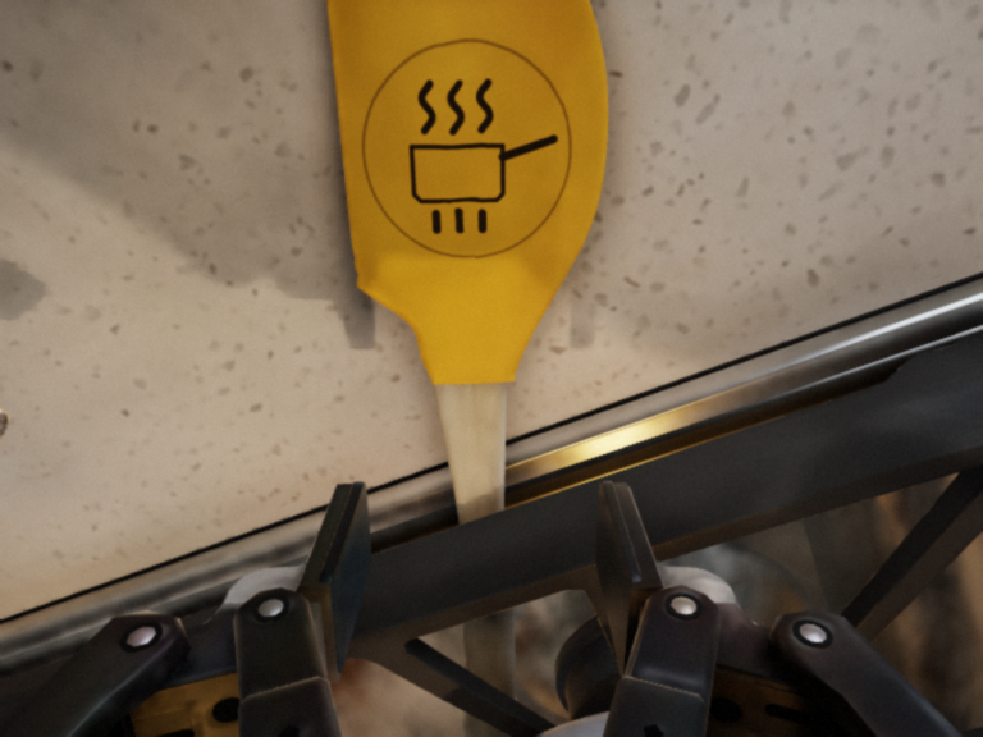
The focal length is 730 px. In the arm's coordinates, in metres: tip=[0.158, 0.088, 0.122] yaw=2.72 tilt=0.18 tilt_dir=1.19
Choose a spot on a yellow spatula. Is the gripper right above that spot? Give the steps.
Yellow spatula: pixel (469, 216)
Where the gripper would land: (482, 400)
Offset right in the image: about -0.003 m
Offset up in the image: about 0.053 m
Image right, in the arm's axes = (cos(yaw), sin(yaw)) = (cos(2.72), sin(2.72)) = (-0.912, 0.409)
Image up, in the arm's axes = (-sin(yaw), cos(yaw)) = (-0.409, -0.912)
Move = offset right * image right + offset up * image up = -0.003 * (-0.912, 0.409) + 0.053 * (-0.409, -0.912) = (-0.019, -0.050) m
Goal = tip + move = (0.158, 0.088) + (-0.019, -0.050) = (0.139, 0.038) m
Distance to move = sqrt((-0.019)^2 + (-0.050)^2) = 0.053 m
Lined up (within 0.02 m)? 0.053 >= 0.02, so no
